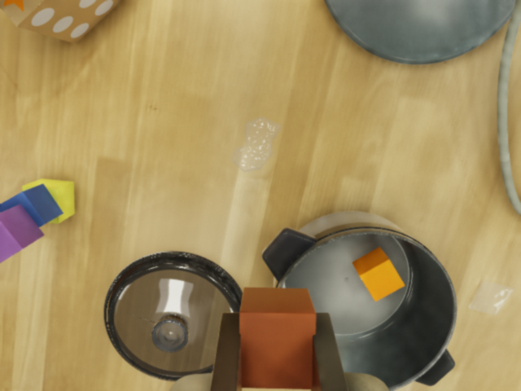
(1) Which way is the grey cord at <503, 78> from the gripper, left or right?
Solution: right
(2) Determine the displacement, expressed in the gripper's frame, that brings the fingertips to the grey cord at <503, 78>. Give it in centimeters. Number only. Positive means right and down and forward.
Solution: [+15.6, -8.4, +15.4]
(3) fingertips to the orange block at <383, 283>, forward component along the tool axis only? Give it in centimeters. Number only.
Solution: 13.9
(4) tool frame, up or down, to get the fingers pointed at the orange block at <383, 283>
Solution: down
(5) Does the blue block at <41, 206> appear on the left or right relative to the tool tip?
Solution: left
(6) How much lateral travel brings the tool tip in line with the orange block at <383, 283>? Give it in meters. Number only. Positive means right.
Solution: +0.086
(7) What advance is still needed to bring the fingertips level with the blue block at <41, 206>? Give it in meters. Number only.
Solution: 0.131
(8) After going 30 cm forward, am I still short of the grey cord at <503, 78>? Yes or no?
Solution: no
